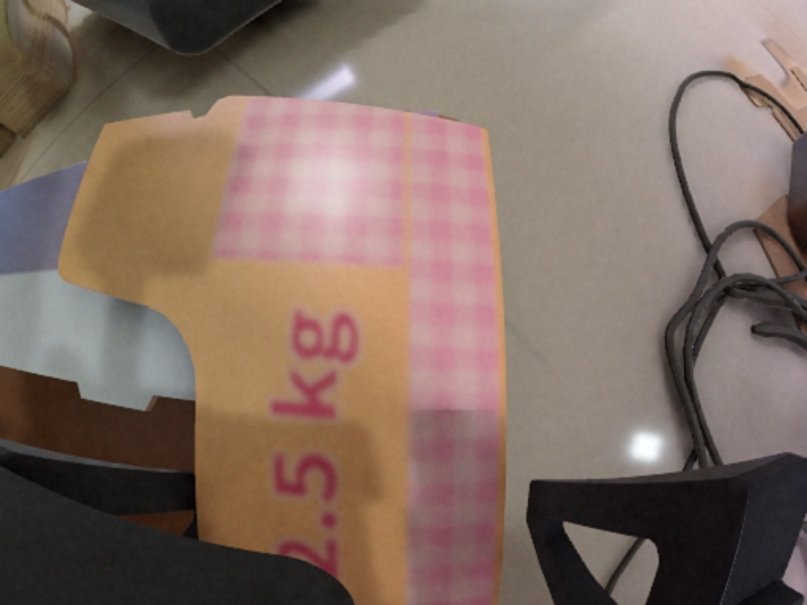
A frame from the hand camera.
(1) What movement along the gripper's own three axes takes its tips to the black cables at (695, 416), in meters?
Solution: Right 0.164m, then up 0.000m, then forward 0.057m.
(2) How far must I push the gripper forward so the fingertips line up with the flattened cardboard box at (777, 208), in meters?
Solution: ~0.091m.
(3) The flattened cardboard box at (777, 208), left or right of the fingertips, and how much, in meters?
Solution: Right 0.311m.
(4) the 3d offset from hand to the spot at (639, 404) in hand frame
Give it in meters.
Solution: Right 0.134m, then up 0.008m, then forward 0.073m.
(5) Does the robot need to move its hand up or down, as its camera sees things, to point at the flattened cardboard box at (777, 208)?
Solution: Up.
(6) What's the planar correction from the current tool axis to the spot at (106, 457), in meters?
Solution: Left 0.172m, then down 0.032m.
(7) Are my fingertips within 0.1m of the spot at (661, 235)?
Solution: No.
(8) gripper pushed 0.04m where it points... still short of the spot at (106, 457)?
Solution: Yes.
